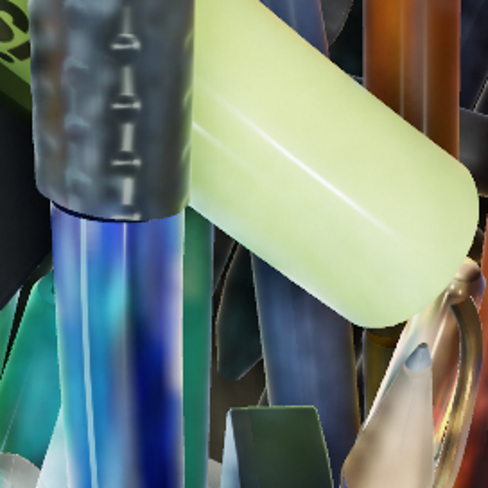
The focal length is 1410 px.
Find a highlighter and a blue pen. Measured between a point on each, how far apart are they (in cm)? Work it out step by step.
Highlighter: at (318, 131), depth ~ 10.9 cm
Blue pen: at (137, 113), depth ~ 9.2 cm
Offset across the image ~ 1.4 cm
Depth offset = 10.9 - 9.2 = 1.7 cm
Distance = sqrt(offset across the image**2 + depth offset**2) = sqrt(1.4**2 + 1.7**2) = 2.2 cm
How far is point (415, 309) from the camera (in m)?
0.118
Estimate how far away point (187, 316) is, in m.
0.134
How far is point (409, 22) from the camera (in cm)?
12.8
